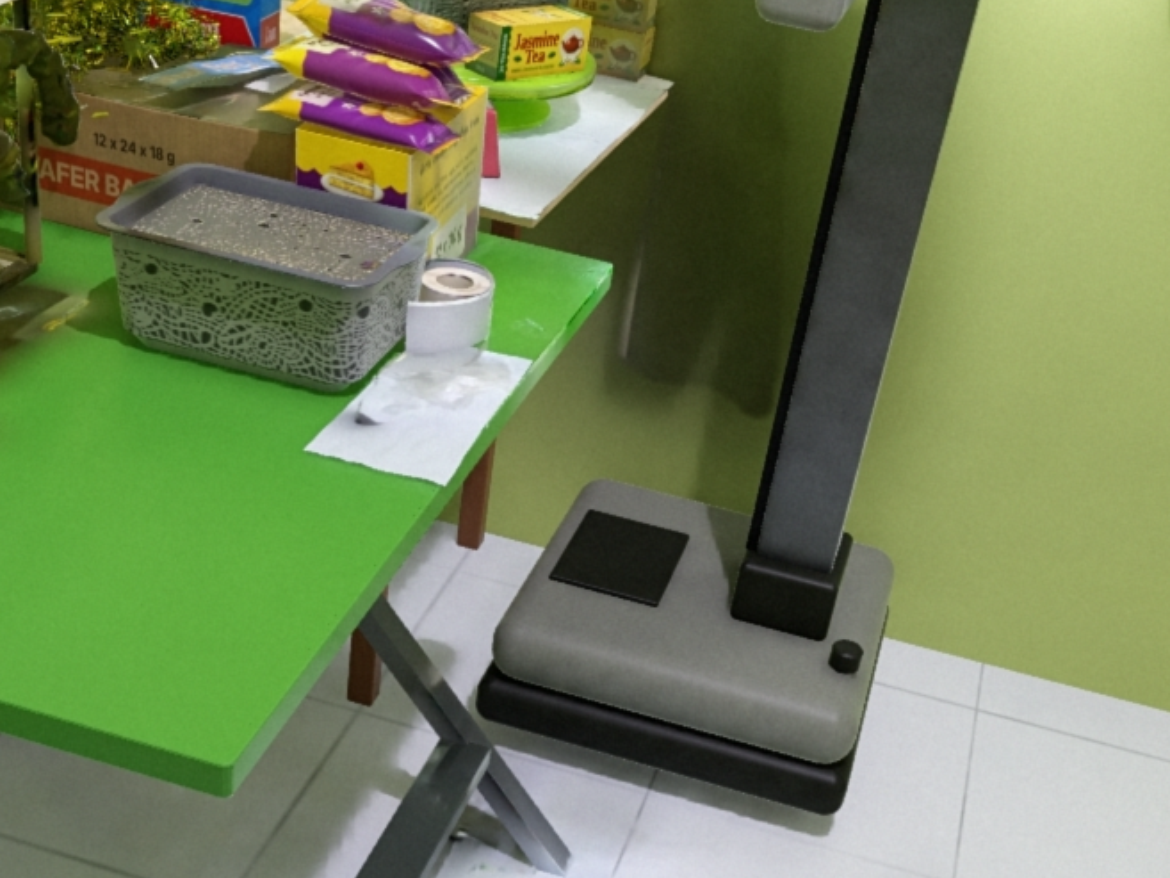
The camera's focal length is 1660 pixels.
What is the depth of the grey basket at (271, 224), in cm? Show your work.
Real span ≈ 25.9 cm
Opposite edges: (124, 190), (418, 258)
Apparent span = √((418 − 124)² + (258 − 190)²) = 302 px
Depth = focal length × real span ÷ apparent span = 1660 × 25.9 ÷ 302 = 142.4 cm
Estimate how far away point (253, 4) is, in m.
1.677
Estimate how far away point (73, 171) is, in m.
1.550
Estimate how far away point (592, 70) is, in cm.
192.5
